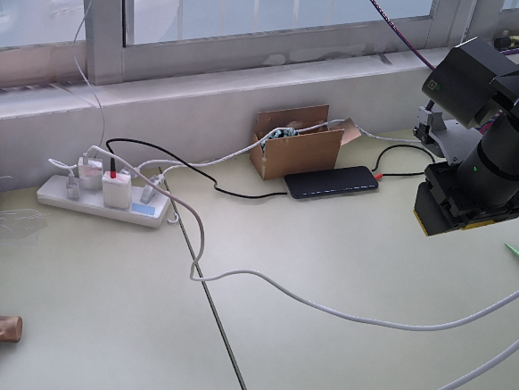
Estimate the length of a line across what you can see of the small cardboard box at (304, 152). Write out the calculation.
Real size ≈ 17.5 cm
Edge pixels: (254, 166), (352, 140)
Apparent size = sqrt((352 - 254)^2 + (166 - 140)^2) = 101 px
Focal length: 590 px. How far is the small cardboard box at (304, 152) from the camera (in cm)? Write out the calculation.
Distance from the camera = focal length * real size / apparent size = 590 * 17.5 / 101 = 102.2 cm
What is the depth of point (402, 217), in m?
0.95
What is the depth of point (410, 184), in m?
1.02
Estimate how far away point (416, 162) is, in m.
1.07
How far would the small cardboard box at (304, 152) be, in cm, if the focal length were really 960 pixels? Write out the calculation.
Distance from the camera = focal length * real size / apparent size = 960 * 17.5 / 101 = 166.3 cm
